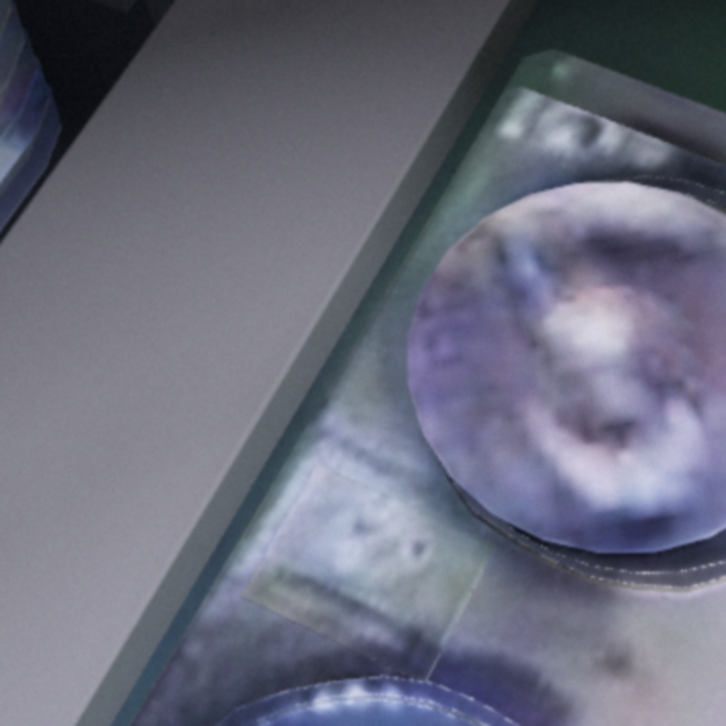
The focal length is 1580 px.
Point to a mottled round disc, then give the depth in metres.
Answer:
(564,369), 0.166 metres

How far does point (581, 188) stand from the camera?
178 millimetres

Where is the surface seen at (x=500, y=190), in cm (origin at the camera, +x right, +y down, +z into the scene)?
(1.6, -2.0, 18.2)

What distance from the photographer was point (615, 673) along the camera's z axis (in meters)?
0.154

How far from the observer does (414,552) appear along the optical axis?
0.162m

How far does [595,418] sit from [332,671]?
3.8cm

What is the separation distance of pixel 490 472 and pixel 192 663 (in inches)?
1.40

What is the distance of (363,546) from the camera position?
162 mm

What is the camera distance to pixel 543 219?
175 millimetres

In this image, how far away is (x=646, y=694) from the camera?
0.503ft

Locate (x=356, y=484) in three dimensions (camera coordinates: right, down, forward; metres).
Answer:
(-0.001, 0.013, 0.166)

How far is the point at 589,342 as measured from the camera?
6.56 inches

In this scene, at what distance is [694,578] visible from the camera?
157 millimetres

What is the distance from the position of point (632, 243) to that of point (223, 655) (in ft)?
0.205
